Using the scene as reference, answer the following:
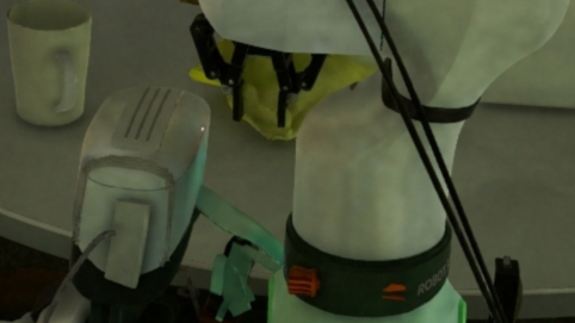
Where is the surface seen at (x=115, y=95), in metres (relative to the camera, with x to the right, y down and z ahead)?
(-0.132, -0.050, 1.799)

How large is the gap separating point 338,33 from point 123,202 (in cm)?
22.4

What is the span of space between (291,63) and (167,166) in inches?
21.45

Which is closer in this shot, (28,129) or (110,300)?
(110,300)

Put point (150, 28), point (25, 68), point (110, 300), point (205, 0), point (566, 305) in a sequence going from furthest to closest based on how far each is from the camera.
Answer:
1. point (150, 28)
2. point (25, 68)
3. point (566, 305)
4. point (110, 300)
5. point (205, 0)

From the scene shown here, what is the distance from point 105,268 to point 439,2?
1.119 ft

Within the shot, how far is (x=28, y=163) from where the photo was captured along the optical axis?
87.22 inches

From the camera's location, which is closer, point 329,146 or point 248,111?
point 329,146

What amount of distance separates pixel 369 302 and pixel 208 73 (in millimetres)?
636

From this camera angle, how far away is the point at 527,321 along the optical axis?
133.94 inches

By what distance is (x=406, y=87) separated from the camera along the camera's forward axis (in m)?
1.60

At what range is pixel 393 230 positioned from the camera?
1.64 meters

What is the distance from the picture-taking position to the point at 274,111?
2.26 meters

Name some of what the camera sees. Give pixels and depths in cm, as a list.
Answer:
- white cup (44, 74): 225.2 cm

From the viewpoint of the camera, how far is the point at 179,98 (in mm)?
1793

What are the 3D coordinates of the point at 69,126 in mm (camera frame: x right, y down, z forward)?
(-212, -34, 2288)

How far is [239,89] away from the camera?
7.352 ft

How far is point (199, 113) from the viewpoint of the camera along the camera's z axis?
70.28 inches
